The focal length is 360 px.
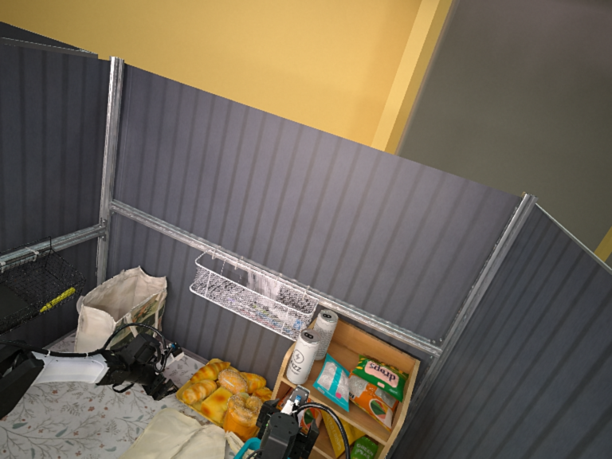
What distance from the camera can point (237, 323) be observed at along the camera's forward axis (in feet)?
4.248

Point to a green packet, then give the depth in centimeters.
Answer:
[381, 379], 98.2 centimeters

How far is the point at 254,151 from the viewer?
106.1cm

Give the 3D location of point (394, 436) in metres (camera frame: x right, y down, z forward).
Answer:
(0.208, 0.489, 0.854)

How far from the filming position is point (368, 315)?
3.616ft

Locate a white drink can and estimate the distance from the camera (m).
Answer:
(300, 366), 0.921 m

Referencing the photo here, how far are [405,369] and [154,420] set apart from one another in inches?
30.31

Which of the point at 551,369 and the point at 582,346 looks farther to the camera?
the point at 551,369

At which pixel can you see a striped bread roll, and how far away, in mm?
[207, 386], 1186 mm

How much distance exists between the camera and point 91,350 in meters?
1.148

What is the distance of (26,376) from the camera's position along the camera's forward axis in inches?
27.39

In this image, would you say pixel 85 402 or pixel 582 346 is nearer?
pixel 582 346

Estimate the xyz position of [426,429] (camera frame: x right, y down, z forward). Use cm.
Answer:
(32.3, 53.7, 96.8)

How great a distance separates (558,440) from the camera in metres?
0.458

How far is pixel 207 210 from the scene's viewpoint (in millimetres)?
1182

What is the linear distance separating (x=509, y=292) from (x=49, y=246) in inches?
49.75

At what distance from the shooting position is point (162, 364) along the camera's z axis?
102.7cm

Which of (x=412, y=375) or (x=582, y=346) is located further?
(x=412, y=375)

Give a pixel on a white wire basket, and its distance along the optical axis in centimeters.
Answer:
(273,290), 113.9 centimeters

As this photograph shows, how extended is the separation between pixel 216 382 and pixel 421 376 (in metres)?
0.700

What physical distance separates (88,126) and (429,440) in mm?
1301

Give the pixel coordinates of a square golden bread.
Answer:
[217,412]
